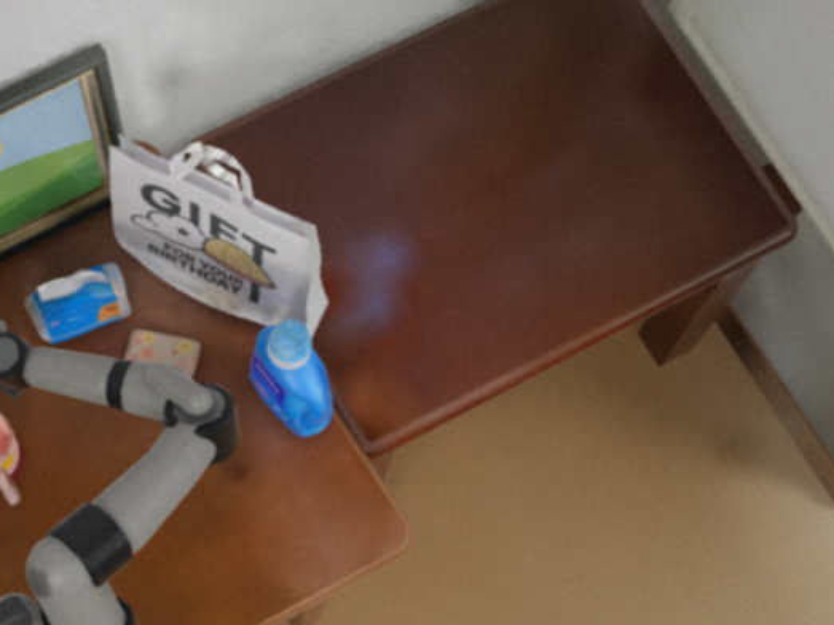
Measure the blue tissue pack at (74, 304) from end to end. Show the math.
Physical span ≈ 14.7 cm
Edges: (32, 320), (124, 286)
Span in pixels = √((124 - 32)² + (320 - 286)²) = 98 px
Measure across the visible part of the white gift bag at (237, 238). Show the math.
Physical span ≈ 35.0 cm
Edges: (110, 175), (320, 280)
Span in pixels = √((320 - 110)² + (280 - 175)²) = 235 px
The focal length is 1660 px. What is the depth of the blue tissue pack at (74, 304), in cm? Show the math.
Depth = focal length × physical span / span in pixels = 1660 × 14.7 / 98 = 249.0 cm
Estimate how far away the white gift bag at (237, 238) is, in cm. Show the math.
Depth = focal length × physical span / span in pixels = 1660 × 35.0 / 235 = 247.2 cm
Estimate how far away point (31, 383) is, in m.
2.126
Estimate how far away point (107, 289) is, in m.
2.501
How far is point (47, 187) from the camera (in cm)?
251.7
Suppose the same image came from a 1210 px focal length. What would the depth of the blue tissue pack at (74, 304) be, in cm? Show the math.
Depth = focal length × physical span / span in pixels = 1210 × 14.7 / 98 = 181.5 cm
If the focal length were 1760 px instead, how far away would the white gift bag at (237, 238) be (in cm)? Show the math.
Depth = focal length × physical span / span in pixels = 1760 × 35.0 / 235 = 262.1 cm
